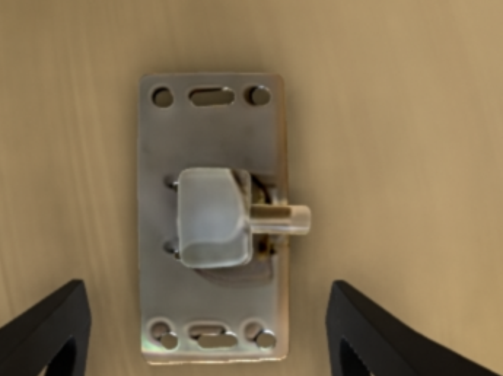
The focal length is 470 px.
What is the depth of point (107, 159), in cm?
12.6
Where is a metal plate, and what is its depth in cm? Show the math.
Position in the image: (239, 295)
Edges: (224, 73), (224, 362)
Apparent size = 362 - 73 = 289 px
Physical size ~ 7.7 cm
Depth = focal length * physical size / apparent size = 470 * 7.7 / 289 = 12.5 cm
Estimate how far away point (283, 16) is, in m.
0.128
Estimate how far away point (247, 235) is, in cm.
11.0
